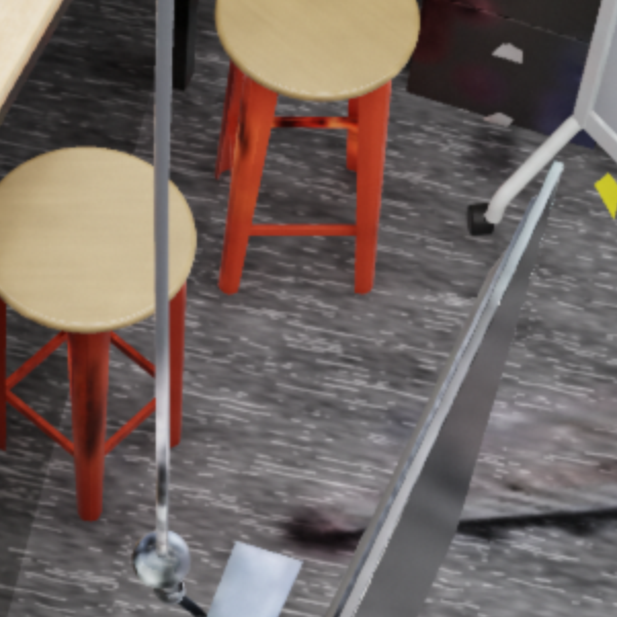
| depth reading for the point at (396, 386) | 15.8 feet |
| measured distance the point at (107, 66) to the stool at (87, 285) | 3.7 feet |
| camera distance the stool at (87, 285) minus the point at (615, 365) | -2.5 feet |
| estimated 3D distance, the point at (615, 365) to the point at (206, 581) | 2.8 feet |
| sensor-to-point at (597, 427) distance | 15.7 feet |
